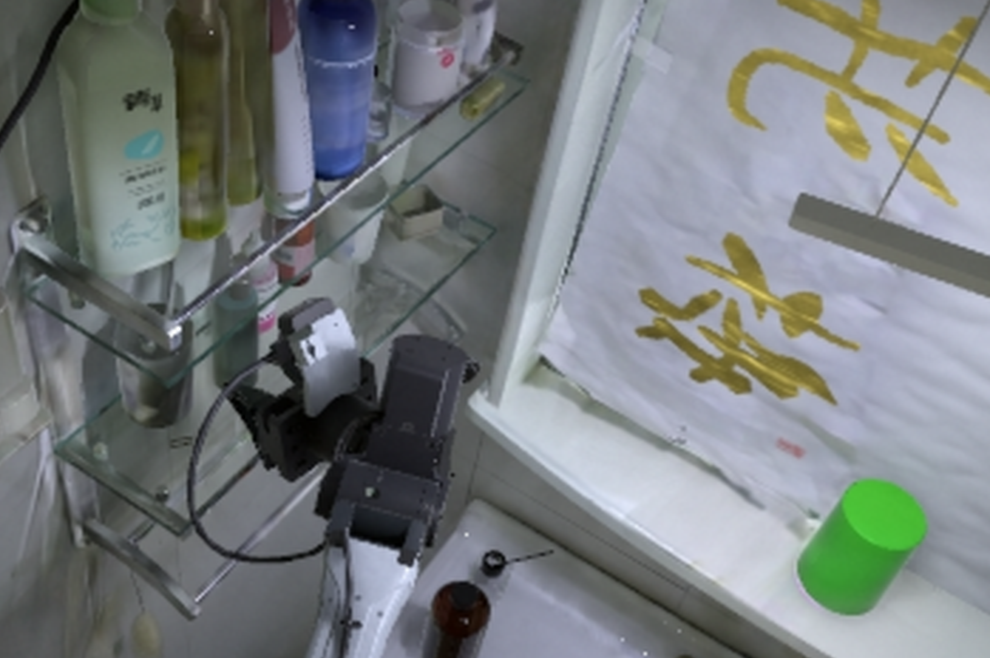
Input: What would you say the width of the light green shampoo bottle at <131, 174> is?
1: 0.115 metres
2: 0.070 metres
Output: 2
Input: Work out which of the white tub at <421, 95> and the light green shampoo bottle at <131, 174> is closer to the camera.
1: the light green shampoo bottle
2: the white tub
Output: 1
